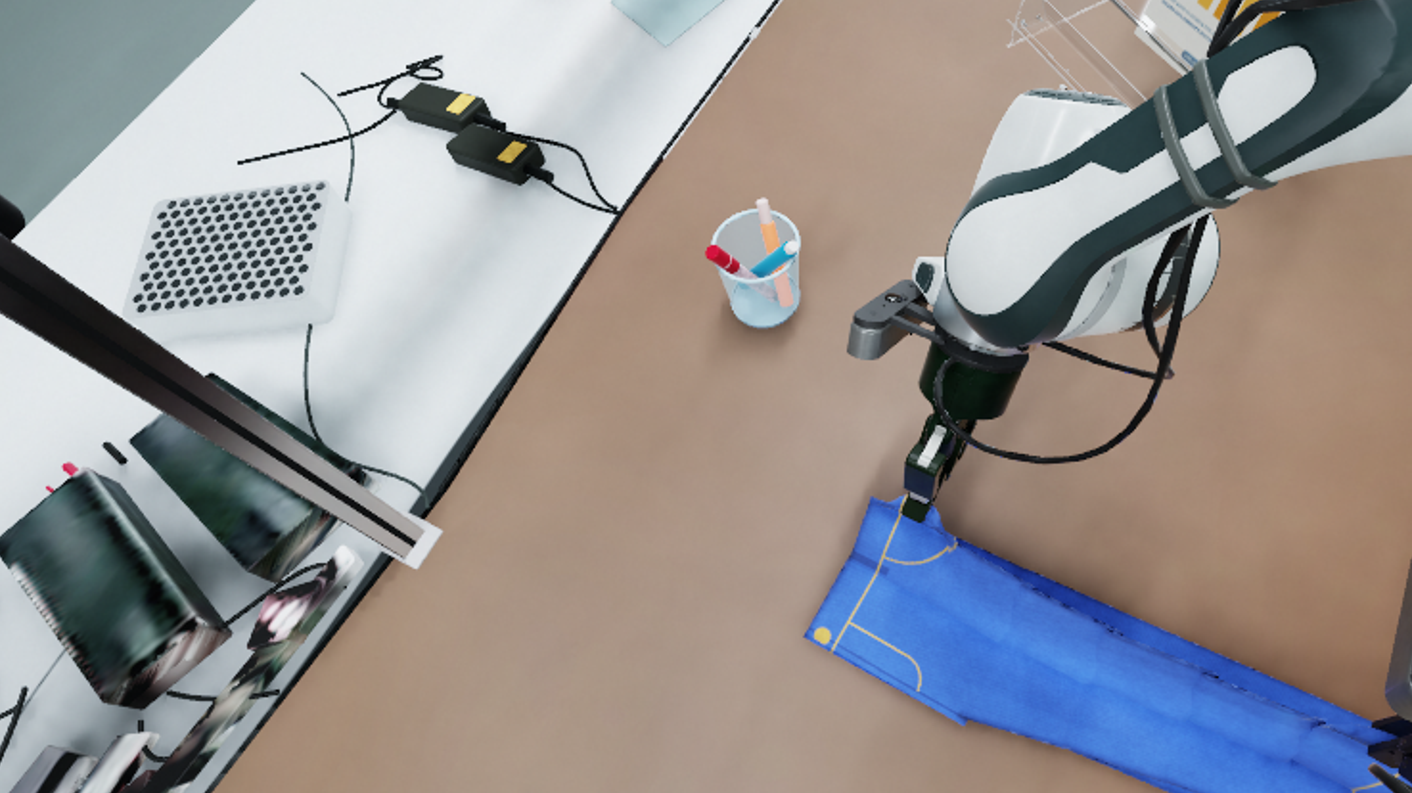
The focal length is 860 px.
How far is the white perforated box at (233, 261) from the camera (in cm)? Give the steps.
Real size ≈ 24.8 cm
Edge pixels: (134, 272), (346, 249)
Size in the image = √((346 − 134)² + (272 − 249)²) = 213 px
Depth = focal length × real size / size in the image = 860 × 24.8 / 213 = 100.1 cm
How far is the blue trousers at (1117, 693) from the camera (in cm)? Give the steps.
Real size ≈ 13.8 cm
Edge pixels: (1086, 758), (1152, 624)
Size in the image = √((1152 − 1086)² + (758 − 624)²) = 149 px
Depth = focal length × real size / size in the image = 860 × 13.8 / 149 = 79.7 cm
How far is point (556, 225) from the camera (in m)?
1.065
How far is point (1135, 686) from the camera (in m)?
0.743
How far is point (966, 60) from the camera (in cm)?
108.9
